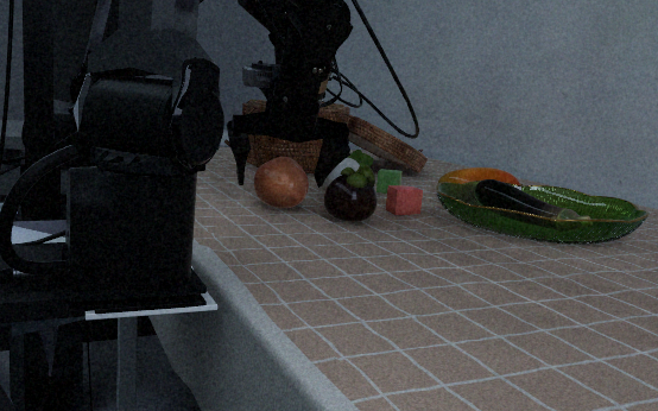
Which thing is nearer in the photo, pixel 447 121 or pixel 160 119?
pixel 160 119

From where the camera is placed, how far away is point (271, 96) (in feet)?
2.369

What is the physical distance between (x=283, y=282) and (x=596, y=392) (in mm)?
240

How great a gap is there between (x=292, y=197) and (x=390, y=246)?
0.176 metres

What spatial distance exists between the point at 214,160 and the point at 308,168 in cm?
22.6

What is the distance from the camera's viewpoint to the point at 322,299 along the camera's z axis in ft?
1.496

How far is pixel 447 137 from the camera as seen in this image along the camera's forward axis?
4.996 feet

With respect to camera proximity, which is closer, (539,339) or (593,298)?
(539,339)

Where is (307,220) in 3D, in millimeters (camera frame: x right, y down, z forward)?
(-26, 18, 726)

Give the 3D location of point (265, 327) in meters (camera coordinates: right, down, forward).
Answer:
(-0.041, 0.079, 0.397)

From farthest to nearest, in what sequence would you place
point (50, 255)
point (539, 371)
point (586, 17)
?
point (586, 17) → point (50, 255) → point (539, 371)

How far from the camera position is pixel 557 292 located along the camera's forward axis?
51.7 cm

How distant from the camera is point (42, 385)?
1.530 meters

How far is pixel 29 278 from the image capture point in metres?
0.418

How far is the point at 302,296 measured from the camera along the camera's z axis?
1.512ft

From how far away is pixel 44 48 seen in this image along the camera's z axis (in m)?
0.655

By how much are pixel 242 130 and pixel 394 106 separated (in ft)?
3.531
